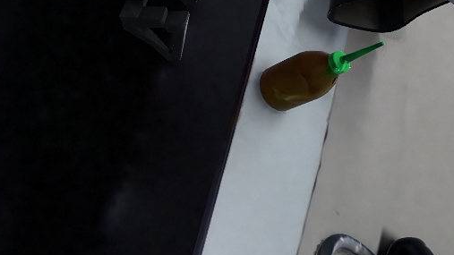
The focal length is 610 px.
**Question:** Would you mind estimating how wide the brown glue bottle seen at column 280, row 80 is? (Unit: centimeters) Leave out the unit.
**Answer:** 6.1

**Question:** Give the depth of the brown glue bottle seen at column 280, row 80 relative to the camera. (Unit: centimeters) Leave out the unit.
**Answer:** 76.7

